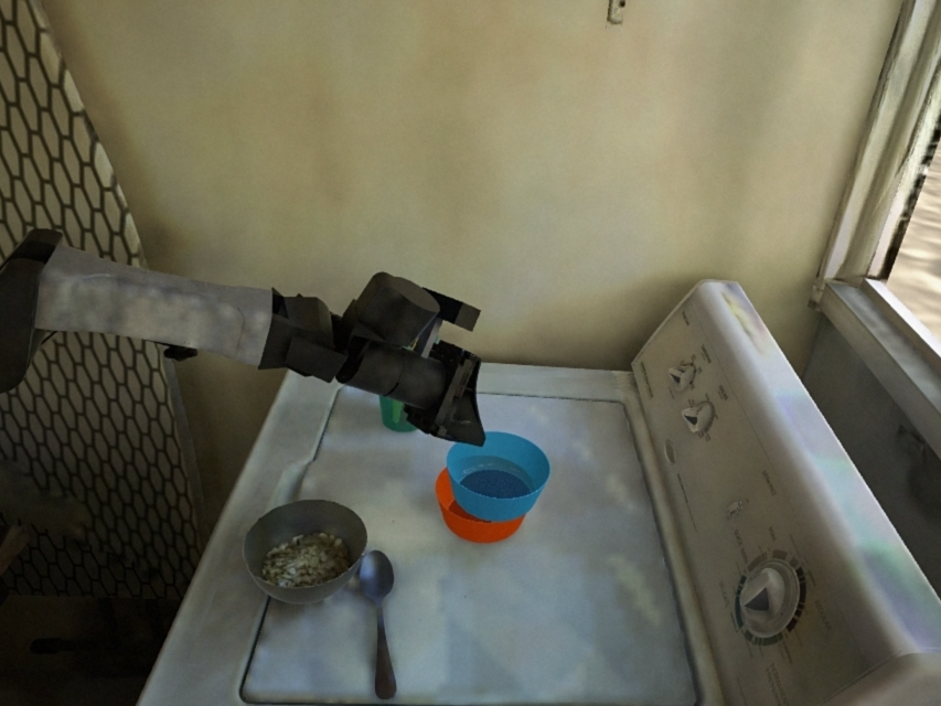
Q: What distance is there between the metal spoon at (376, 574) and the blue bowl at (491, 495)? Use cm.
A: 15.3 centimeters
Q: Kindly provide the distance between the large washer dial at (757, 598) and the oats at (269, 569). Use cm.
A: That's roughly 49.5 centimeters.
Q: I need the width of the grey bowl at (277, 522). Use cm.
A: roughly 12.0 centimeters
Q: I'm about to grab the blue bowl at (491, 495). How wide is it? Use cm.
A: Something like 11.7 centimeters.
